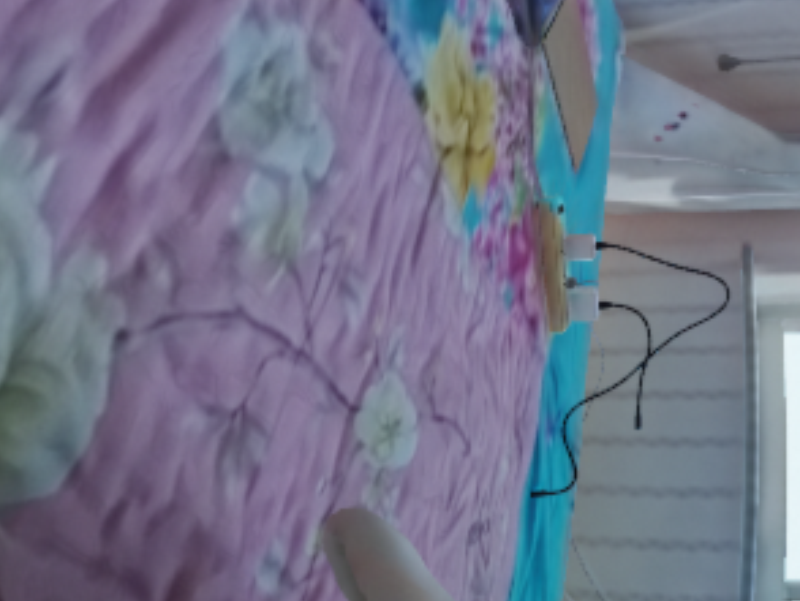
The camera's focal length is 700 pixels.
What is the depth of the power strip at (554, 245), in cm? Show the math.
True span ≈ 18.6 cm
Edges: (550, 196), (563, 334)
Apparent span = √((563 - 550)² + (334 - 196)²) = 139 px
Distance = focal length × true span / apparent span = 700 × 18.6 / 139 = 93.7 cm
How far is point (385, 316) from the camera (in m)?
0.505
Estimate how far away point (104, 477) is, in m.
0.271
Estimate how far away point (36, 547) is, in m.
0.231
